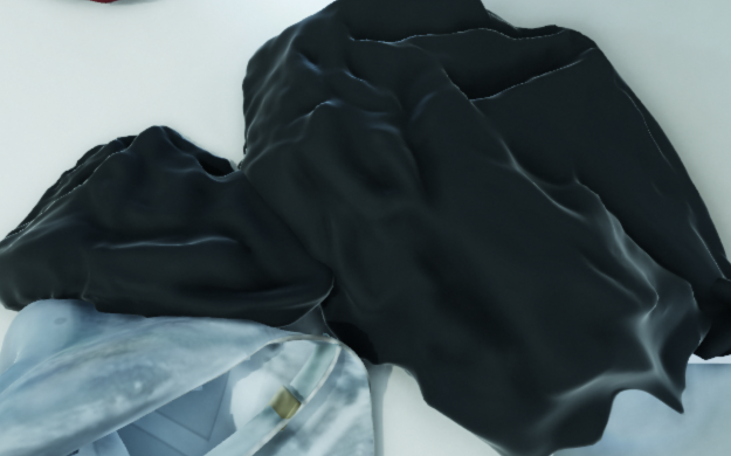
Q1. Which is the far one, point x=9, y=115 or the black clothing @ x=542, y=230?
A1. Point x=9, y=115

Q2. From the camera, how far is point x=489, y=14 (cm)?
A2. Roughly 27.6 centimetres

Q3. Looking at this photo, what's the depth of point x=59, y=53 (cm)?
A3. Roughly 26.1 centimetres

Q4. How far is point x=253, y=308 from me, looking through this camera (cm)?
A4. Roughly 18.6 centimetres

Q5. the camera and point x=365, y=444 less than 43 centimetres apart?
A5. Yes

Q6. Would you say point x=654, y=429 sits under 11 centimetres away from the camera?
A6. No

